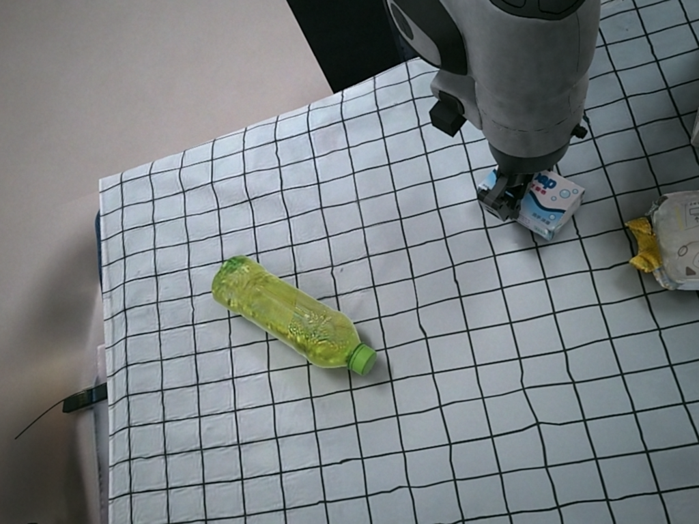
Give me the depth of the green clear bottle near (336, 338). Round it.
Estimated at 65 cm.
How far off is the spot at (605, 461) from whoever took this picture? Round it.
Maybe 60 cm.
What's the depth of the spot at (552, 119) in this frame? Round it.
Somewhere near 47 cm.
In terms of depth, which comes first from the camera: the spot at (588, 390) or the spot at (344, 277)?
Pretty sure it's the spot at (588, 390).
what depth is the spot at (529, 499) at
Round it.
The camera is 61 cm from the spot at (529, 499).
In terms of distance to the camera, which is greater: the spot at (302, 190) or the spot at (533, 202)?
It would be the spot at (302, 190).
